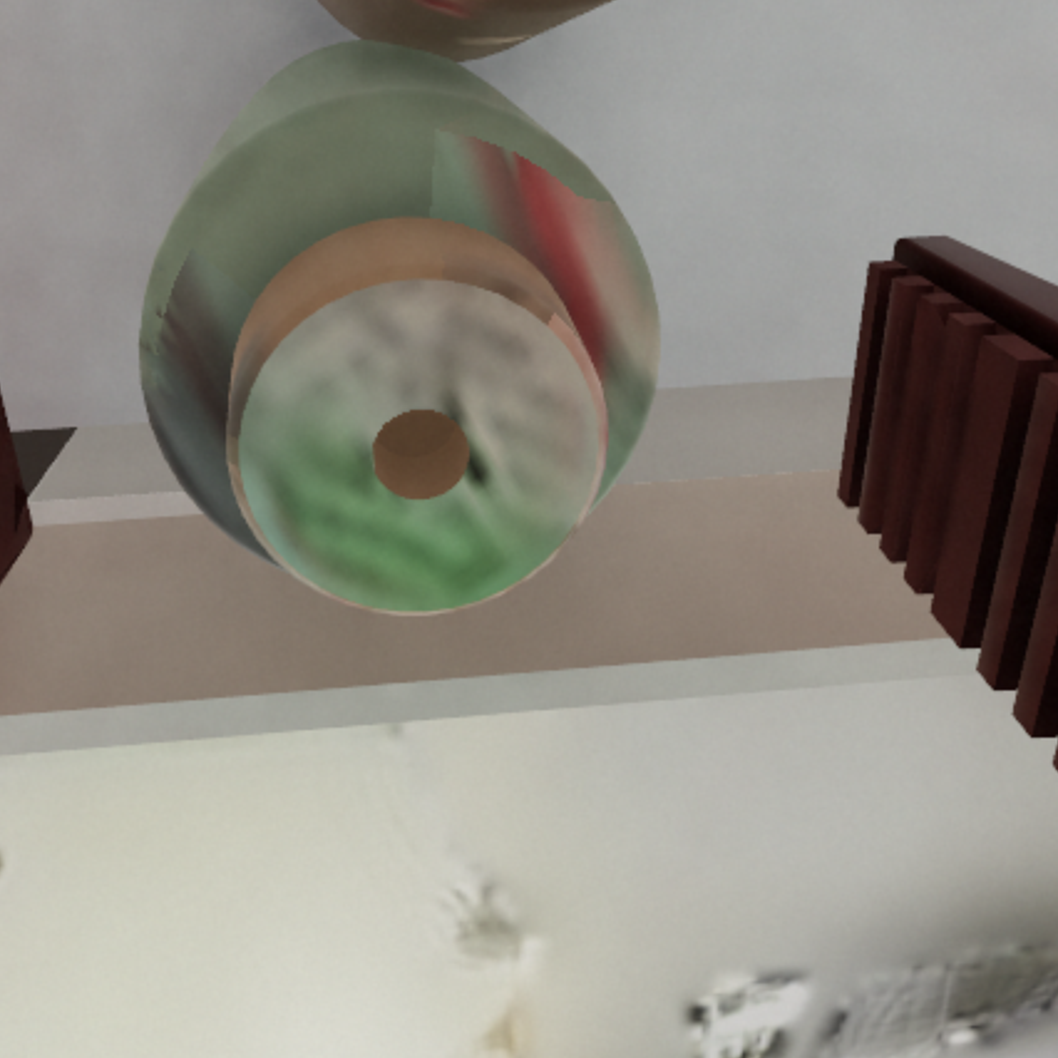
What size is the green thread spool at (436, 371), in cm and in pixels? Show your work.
Physical span ~ 4.3 cm
Opposite edges: (194, 180), (600, 501)
Span in the image = sqrt((600 - 194)**2 + (501 - 180)**2) = 518 px
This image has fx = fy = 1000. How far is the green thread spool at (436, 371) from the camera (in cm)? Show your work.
Depth = focal length * physical span / span in the image = 1000 * 4.3 / 518 = 8.3 cm
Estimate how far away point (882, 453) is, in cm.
7.4
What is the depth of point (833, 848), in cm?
11.3
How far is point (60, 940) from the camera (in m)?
0.111
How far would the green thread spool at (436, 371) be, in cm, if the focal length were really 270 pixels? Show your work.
Depth = focal length * physical span / span in the image = 270 * 4.3 / 518 = 2.2 cm
